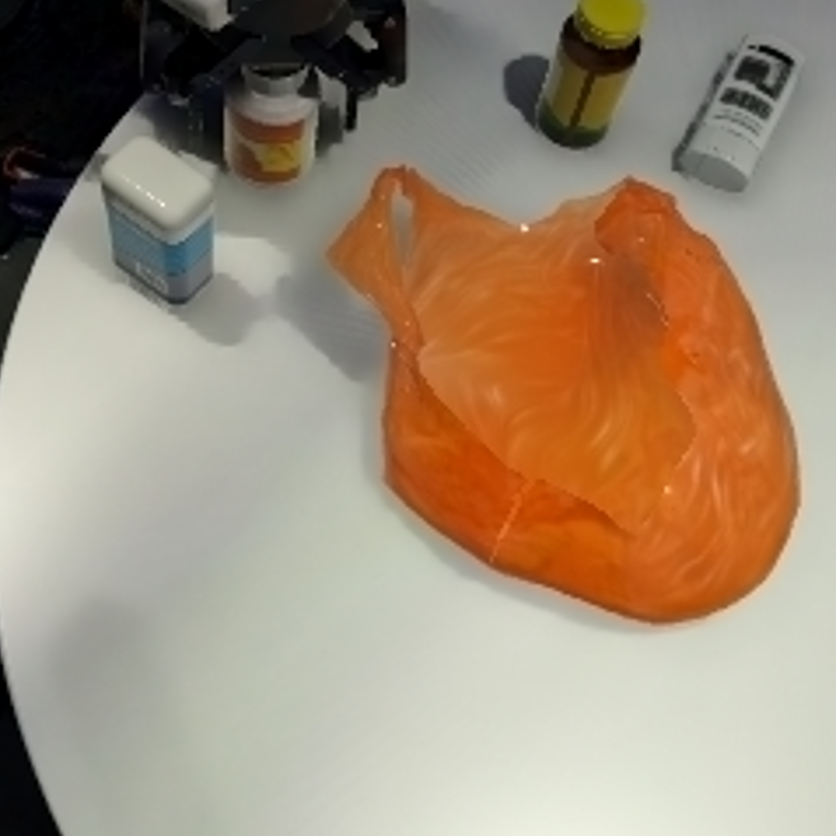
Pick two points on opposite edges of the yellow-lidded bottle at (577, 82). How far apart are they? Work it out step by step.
Physical size ~ 4.9 cm
Opposite edges: (549, 72), (622, 100)
Size in pixels = sqrt((622 - 549)**2 + (100 - 72)**2) = 78 px
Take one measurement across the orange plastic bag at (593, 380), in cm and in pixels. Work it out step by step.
Physical size ~ 21.2 cm
Opposite edges: (382, 433), (762, 338)
Size in pixels = sqrt((762 - 382)**2 + (433 - 338)**2) = 392 px
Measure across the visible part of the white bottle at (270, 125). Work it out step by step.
Physical size ~ 5.7 cm
Opposite edges: (223, 125), (318, 125)
Size in pixels = 318 - 223 = 95 px
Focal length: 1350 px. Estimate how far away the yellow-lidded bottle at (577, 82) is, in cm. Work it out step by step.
Depth = focal length * physical size / size in pixels = 1350 * 4.9 / 78 = 84.8 cm
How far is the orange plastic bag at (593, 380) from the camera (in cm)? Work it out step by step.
Depth = focal length * physical size / size in pixels = 1350 * 21.2 / 392 = 73.0 cm
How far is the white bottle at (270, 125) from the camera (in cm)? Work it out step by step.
Depth = focal length * physical size / size in pixels = 1350 * 5.7 / 95 = 81.0 cm
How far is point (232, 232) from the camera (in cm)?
83.1
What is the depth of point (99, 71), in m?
1.01
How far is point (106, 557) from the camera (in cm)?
72.6
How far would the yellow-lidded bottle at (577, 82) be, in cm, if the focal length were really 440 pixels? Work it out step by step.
Depth = focal length * physical size / size in pixels = 440 * 4.9 / 78 = 27.6 cm
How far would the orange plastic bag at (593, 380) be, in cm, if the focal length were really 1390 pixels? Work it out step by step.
Depth = focal length * physical size / size in pixels = 1390 * 21.2 / 392 = 75.2 cm
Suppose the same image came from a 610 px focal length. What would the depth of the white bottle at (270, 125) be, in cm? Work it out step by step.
Depth = focal length * physical size / size in pixels = 610 * 5.7 / 95 = 36.6 cm
